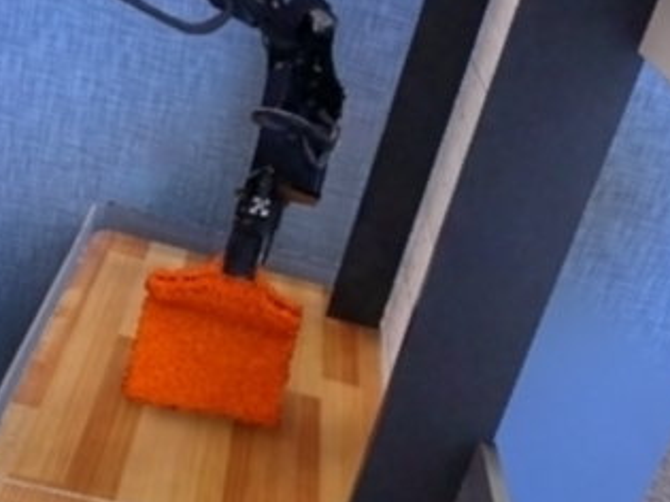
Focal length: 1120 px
**Question:** Guess how far the orange cloth at column 215, row 324 is from the lens.
**Answer:** 74.2 cm

**Question:** What's the camera's distance to pixel column 220, row 345?
**Answer:** 74.2 cm

**Question:** Measure how far the orange cloth at column 215, row 324 and pixel column 220, row 345 are from each other.
**Answer:** 1.4 cm

**Question:** Tell me the distance between the camera and pixel column 198, row 386.
**Answer:** 73.5 cm

**Question:** If I'm looking through this camera, how far away is pixel column 269, row 337?
**Answer:** 74.5 cm

